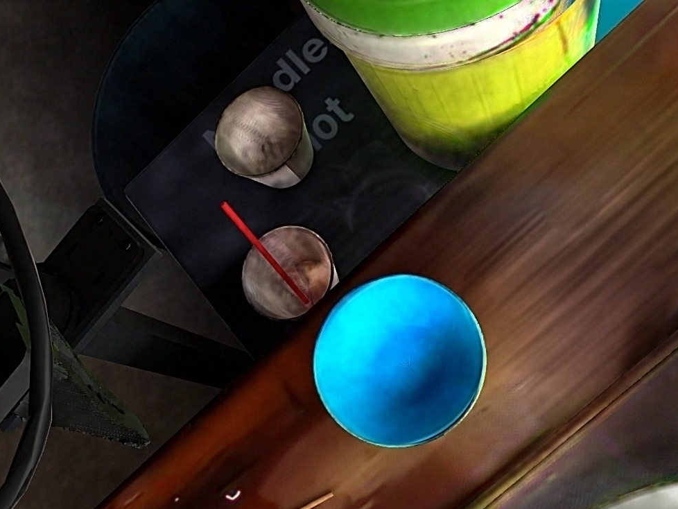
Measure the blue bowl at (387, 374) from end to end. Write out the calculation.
Physical size ≈ 12.1 cm
Edges: (337, 422), (460, 298)
Size in pixels = sqrt((460 - 337)^2 + (422 - 298)^2) = 175 px
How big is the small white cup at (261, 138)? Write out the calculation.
Physical size ≈ 9.9 cm
Edges: (247, 90), (275, 187)
Size in pixels = sqrt((275 - 247)^2 + (187 - 90)^2) = 101 px
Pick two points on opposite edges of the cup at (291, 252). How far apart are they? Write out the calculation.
Physical size ≈ 8.5 cm
Edges: (242, 265), (326, 243)
Size in pixels = sqrt((326 - 242)^2 + (265 - 243)^2) = 87 px
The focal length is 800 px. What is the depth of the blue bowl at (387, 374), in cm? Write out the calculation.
Depth = focal length * physical size / size in pixels = 800 * 12.1 / 175 = 55.3 cm
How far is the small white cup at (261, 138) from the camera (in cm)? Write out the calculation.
Depth = focal length * physical size / size in pixels = 800 * 9.9 / 101 = 78.4 cm
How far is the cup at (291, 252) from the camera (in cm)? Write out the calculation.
Depth = focal length * physical size / size in pixels = 800 * 8.5 / 87 = 78.2 cm
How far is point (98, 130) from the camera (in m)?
1.15
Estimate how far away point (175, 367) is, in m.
0.89
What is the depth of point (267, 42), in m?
1.29
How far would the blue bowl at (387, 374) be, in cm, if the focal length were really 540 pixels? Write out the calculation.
Depth = focal length * physical size / size in pixels = 540 * 12.1 / 175 = 37.3 cm
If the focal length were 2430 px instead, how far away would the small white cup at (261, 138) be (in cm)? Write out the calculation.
Depth = focal length * physical size / size in pixels = 2430 * 9.9 / 101 = 238.2 cm
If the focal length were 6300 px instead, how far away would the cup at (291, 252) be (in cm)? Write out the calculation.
Depth = focal length * physical size / size in pixels = 6300 * 8.5 / 87 = 615.5 cm
